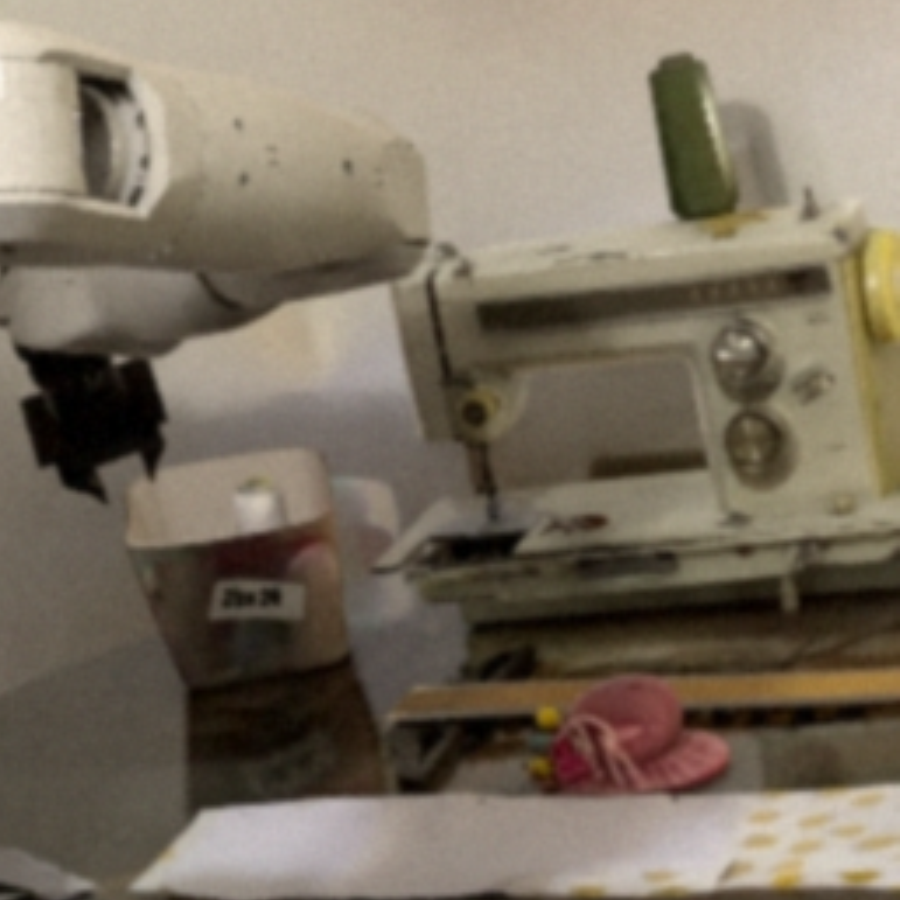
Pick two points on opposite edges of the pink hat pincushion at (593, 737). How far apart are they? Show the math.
Actual size: about 11.4 cm
Opposite edges: (529, 742), (703, 731)
Size in pixels = sqrt((703 - 529)^2 + (742 - 731)^2) = 174 px
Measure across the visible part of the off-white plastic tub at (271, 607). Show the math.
Actual size: about 15.0 cm
Opposite edges: (140, 587), (339, 550)
Size in pixels = sqrt((339 - 140)^2 + (587 - 550)^2) = 202 px
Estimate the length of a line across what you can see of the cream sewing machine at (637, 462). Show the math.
Actual size: about 28.4 cm
Opposite edges: (629, 228), (642, 608)
Size in pixels = sqrt((642 - 629)^2 + (608 - 228)^2) = 380 px
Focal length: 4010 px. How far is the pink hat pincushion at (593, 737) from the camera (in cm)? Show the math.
Depth = focal length * actual size / size in pixels = 4010 * 11.4 / 174 = 262.7 cm
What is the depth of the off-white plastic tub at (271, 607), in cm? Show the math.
Depth = focal length * actual size / size in pixels = 4010 * 15.0 / 202 = 297.8 cm
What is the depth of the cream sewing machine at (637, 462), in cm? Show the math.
Depth = focal length * actual size / size in pixels = 4010 * 28.4 / 380 = 299.7 cm
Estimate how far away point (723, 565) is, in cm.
285.6
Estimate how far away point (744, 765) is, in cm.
259.2
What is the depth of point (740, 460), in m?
2.834
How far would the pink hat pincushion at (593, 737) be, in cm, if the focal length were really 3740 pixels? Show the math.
Depth = focal length * actual size / size in pixels = 3740 * 11.4 / 174 = 245.0 cm
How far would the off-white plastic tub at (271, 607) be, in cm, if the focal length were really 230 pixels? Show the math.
Depth = focal length * actual size / size in pixels = 230 * 15.0 / 202 = 17.1 cm
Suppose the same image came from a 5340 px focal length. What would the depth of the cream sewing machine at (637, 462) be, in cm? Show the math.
Depth = focal length * actual size / size in pixels = 5340 * 28.4 / 380 = 399.1 cm
